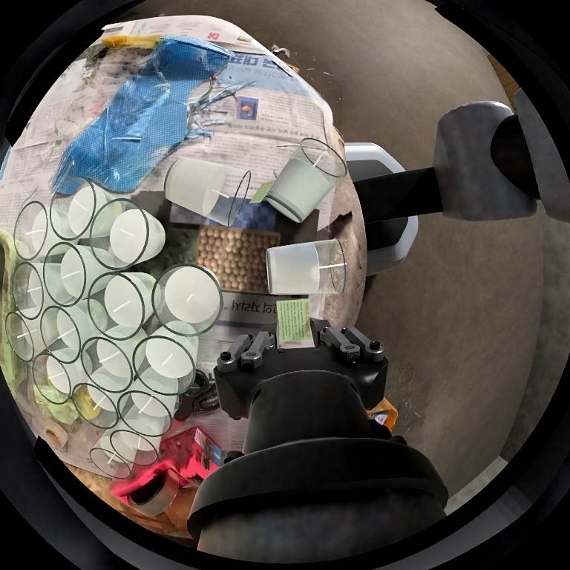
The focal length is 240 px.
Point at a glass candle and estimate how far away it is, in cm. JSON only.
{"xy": [314, 162], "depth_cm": 23.6}
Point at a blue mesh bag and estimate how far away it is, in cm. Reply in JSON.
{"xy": [138, 110], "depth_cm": 23.3}
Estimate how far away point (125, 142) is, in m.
0.238
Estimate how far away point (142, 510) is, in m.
0.191
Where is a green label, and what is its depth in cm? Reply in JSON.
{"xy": [295, 324], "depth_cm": 23.1}
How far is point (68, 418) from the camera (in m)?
0.239
